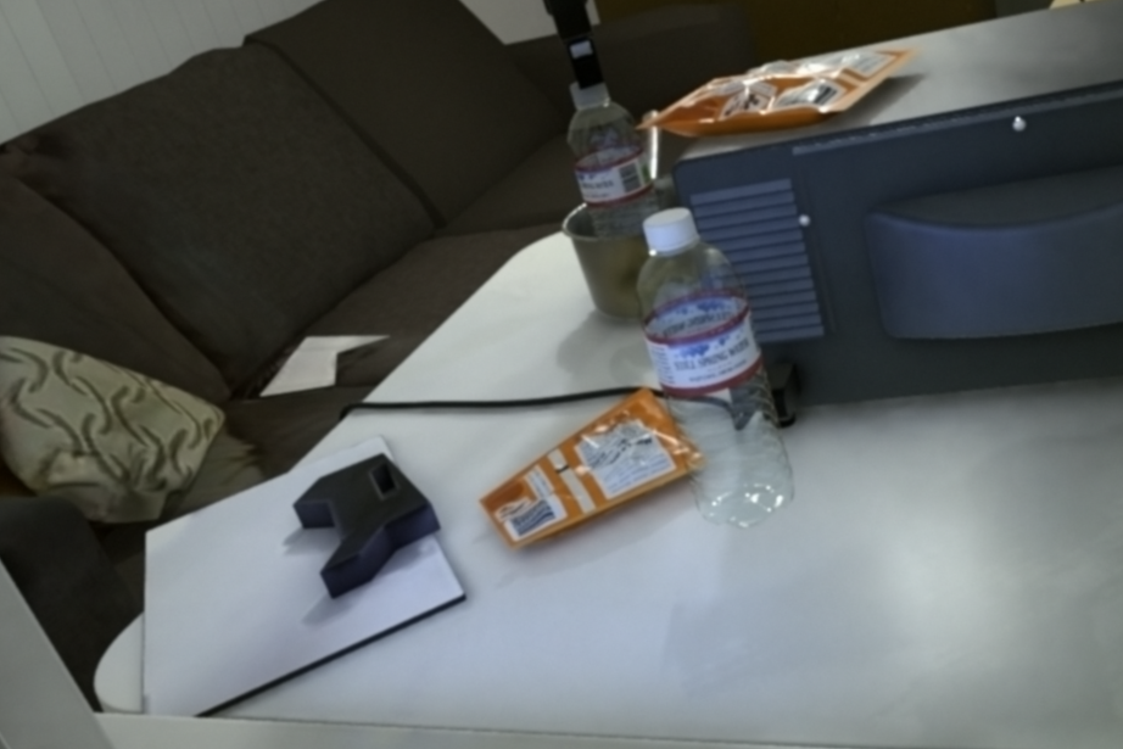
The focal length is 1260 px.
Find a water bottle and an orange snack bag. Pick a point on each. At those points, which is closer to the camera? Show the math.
Water bottle: at (733, 395), depth ≈ 73.1 cm
Orange snack bag: at (579, 464), depth ≈ 86.3 cm
Compare the depths: 73.1 < 86.3
Closer: water bottle
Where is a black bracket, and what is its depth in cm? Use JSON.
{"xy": [396, 515], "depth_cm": 85.3}
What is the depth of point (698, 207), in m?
0.788
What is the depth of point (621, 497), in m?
0.821
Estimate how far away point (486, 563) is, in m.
0.822
